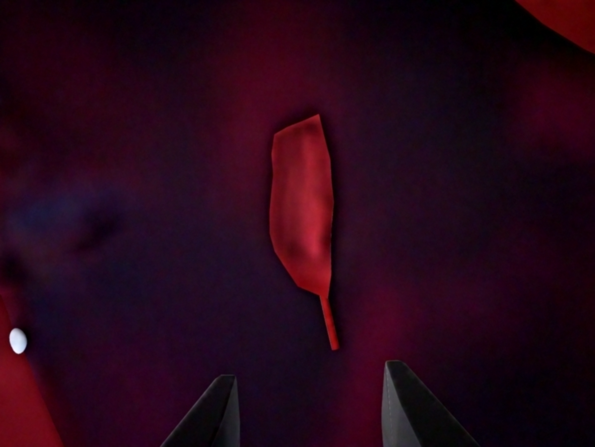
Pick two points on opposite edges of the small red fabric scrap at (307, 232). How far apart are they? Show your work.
True size ~ 1.6 cm
Opposite edges: (270, 234), (331, 231)
Size in pixels = sqrt((331 - 270)**2 + (234 - 231)**2) = 61 px
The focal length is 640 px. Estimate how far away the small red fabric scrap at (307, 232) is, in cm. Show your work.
Distance = focal length * true size / size in pixels = 640 * 1.6 / 61 = 16.8 cm
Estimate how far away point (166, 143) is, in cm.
17.0
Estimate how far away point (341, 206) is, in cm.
16.5
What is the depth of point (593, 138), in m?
0.16
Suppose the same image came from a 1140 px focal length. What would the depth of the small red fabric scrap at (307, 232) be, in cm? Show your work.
Distance = focal length * true size / size in pixels = 1140 * 1.6 / 61 = 29.9 cm
